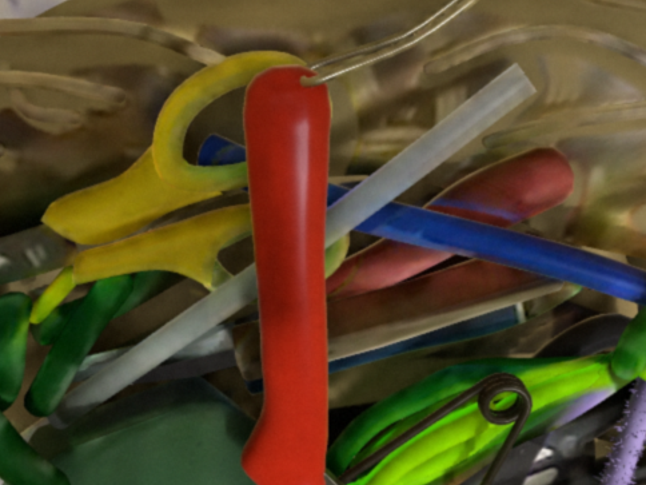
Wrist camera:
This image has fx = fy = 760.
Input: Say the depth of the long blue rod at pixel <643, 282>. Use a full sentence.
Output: The picture puts the long blue rod at pixel <643, 282> at a depth of 6.7 inches.
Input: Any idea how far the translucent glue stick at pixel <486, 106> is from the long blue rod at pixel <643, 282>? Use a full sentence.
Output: Measured point to point, the translucent glue stick at pixel <486, 106> and the long blue rod at pixel <643, 282> are 2.2 inches apart.
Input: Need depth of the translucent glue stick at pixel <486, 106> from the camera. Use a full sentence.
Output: The camera is separated from the translucent glue stick at pixel <486, 106> by 5.9 inches.
